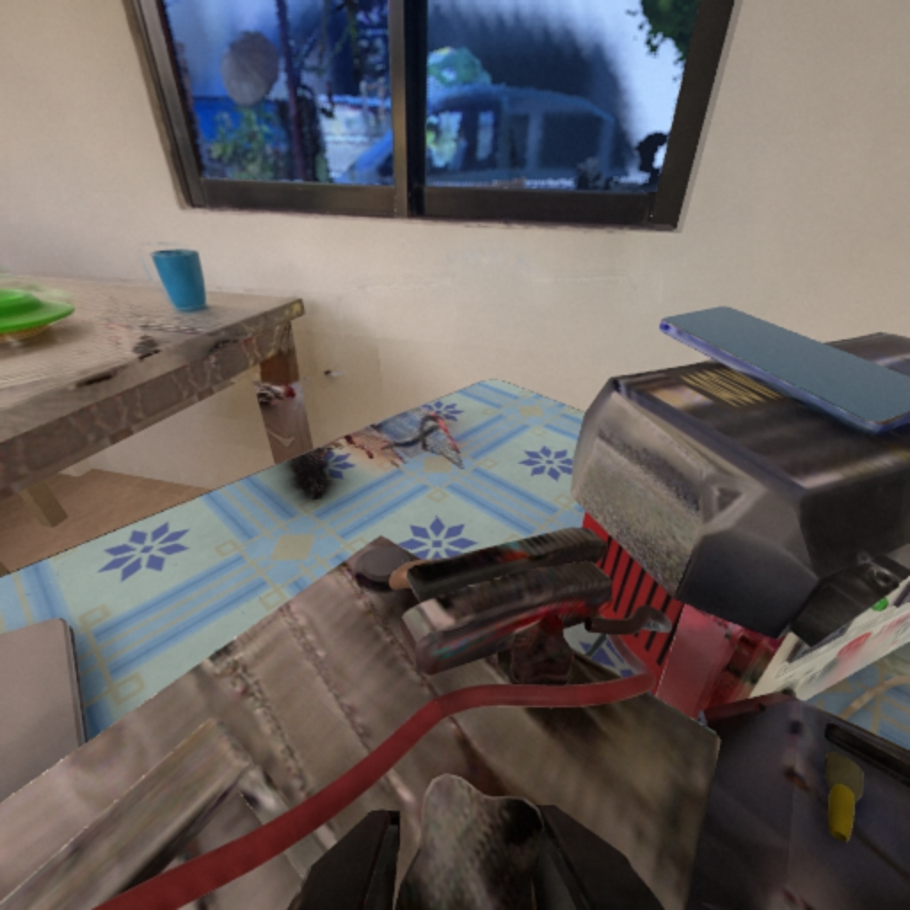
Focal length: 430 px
Q1. If the gripper were to line up with the smartphone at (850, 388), would it shift left or right? Reply in plain English.
A1. Going by the photo, right.

Q2. What left/right and up/down correction puts the black clamp dead ahead of the jaws? Reply in plain English.
A2. Move the gripper 0.4 in right and 0.7 in up.

Q3. Along the direction of approach, how far does the black clamp lie ahead of the tips? Reply in plain English.
A3. The black clamp is 2.3 in ahead.

Q4. Please estimate how far the black housing at (740, 468) lies ahead of the gripper tips along its pointing axis. Reply in plain English.
A4. That'd be 5.4 in.

Q5. Tell me the along-axis distance from the gripper's tips to the smartphone. Reply in plain English.
A5. Something like 7.5 in.

Q6. How far left or right should I steer the arm to line up with the black housing at (740, 468)? Reply in plain English.
A6. Approximately 5.2 in right.

Q7. Per the end effector's camera, does it need to go up or down to point at the black housing at (740, 468)? Reply in plain English.
A7. The answer is up.

